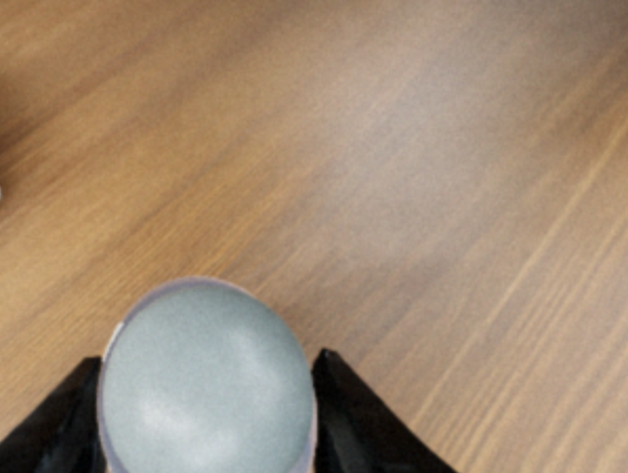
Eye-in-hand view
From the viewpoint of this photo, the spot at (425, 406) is 23.8 cm away.
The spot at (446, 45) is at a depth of 34.9 cm.
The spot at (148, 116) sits 26.2 cm from the camera.
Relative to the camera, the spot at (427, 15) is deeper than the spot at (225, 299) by 29.6 cm.
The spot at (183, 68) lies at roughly 28.4 cm from the camera.
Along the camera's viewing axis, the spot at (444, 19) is 36.0 cm out.
